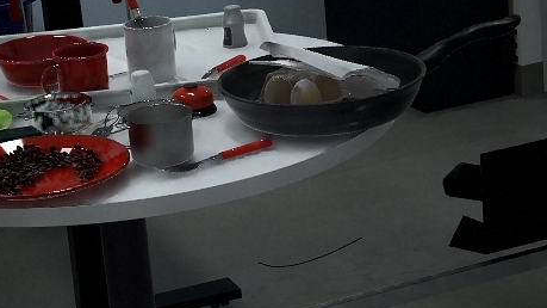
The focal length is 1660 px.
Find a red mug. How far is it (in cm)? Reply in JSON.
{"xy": [72, 60], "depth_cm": 259.0}
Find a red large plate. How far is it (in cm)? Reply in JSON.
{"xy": [113, 161], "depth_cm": 229.2}
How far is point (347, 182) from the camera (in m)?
4.30
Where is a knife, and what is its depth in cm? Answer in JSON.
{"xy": [134, 5], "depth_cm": 273.3}
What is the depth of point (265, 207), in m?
4.18
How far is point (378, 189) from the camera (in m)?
4.22
